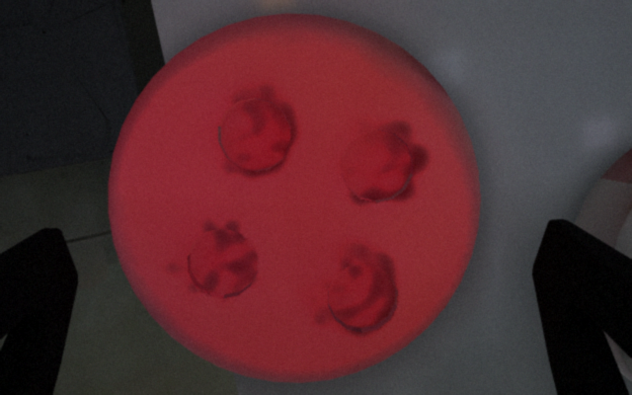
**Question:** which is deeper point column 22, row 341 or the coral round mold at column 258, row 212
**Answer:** The farther one is the coral round mold at column 258, row 212.

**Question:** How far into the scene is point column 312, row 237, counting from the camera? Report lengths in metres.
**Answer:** Roughly 0.121 metres.

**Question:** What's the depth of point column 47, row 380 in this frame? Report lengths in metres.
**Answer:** Somewhere near 0.102 metres.

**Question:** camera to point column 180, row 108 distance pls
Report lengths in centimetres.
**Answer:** Looks like 11.7 centimetres.

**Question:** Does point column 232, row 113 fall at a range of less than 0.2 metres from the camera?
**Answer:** yes

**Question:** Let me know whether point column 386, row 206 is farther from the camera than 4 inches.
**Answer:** yes

